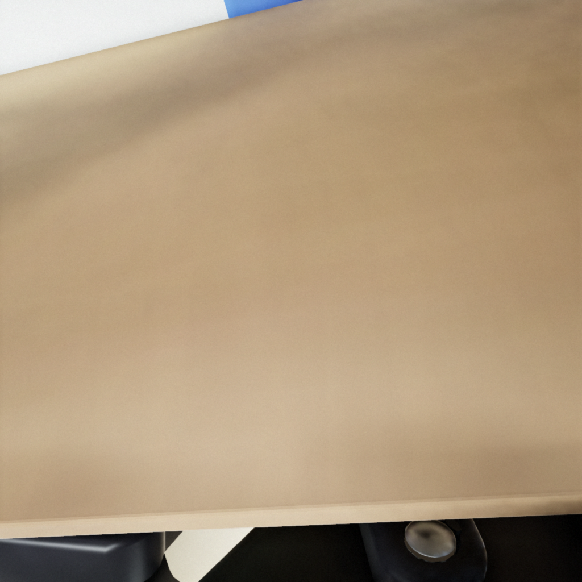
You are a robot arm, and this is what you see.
Checking: how far is the spot at (30, 290) from my camera right now? -> 9.6 cm.
Tell me the distance from the viewpoint to the spot at (251, 488). -> 6.2 cm.
Along the viewing direction, how far away is the spot at (439, 370)? -> 6.6 cm.
Guess how far the spot at (373, 414) is from the lens. -> 6.5 cm.
distance camera the spot at (474, 264) -> 7.5 cm.
